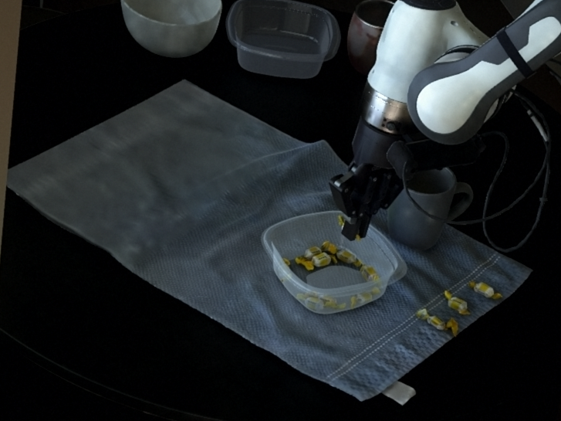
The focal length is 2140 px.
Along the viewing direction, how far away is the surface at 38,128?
10.2 feet.
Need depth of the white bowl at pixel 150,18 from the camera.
11.1 feet.
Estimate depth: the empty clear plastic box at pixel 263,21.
11.2 feet.
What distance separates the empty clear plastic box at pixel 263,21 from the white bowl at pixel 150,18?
0.6 feet.
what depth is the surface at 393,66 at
8.8 feet.
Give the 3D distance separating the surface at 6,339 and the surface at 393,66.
2.0 feet.
